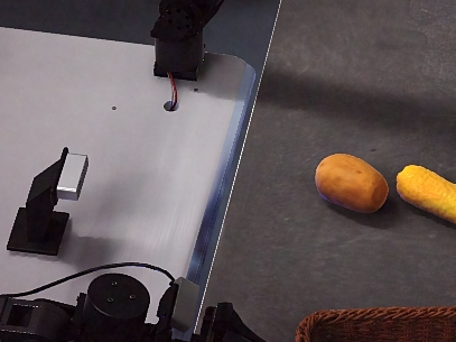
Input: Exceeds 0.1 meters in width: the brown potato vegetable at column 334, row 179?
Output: no
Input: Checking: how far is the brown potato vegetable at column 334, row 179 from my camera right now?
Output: 2.8 meters
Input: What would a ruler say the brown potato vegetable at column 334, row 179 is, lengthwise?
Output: 0.1 meters
